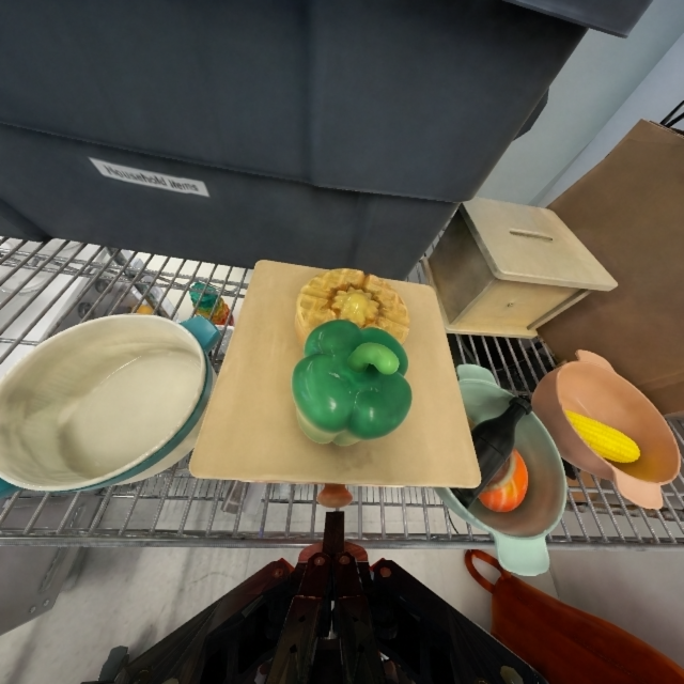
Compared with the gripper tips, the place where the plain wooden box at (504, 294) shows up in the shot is higher.
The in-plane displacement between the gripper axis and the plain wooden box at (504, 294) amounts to 20 centimeters right and 19 centimeters up.
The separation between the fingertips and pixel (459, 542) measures 12 centimeters.
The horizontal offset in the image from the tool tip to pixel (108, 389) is 21 centimeters left.
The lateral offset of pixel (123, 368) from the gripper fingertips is 21 centimeters left.
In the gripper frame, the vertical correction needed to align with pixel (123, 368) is 10 centimeters up.
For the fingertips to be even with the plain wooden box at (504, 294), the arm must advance 10 centimeters.
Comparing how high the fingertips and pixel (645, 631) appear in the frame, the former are higher.
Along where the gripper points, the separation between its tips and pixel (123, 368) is 6 centimeters.
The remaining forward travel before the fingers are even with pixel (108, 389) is 5 centimeters.
